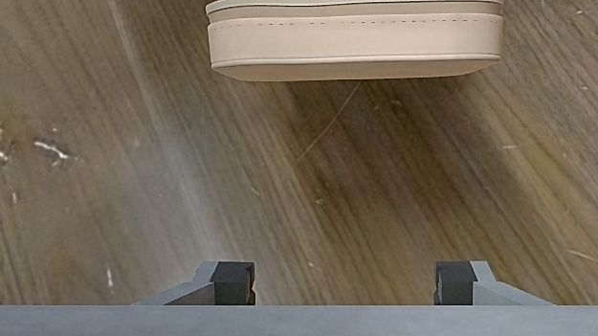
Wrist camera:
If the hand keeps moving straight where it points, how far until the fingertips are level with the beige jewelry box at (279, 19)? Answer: 1.1 in ahead.
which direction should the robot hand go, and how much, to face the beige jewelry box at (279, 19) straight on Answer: 0.8 in to the left and 2.9 in up to line up with the beige jewelry box at (279, 19).
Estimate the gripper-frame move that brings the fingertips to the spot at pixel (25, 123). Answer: Shift 7.2 in to the left, 0.2 in up and 8.1 in forward.
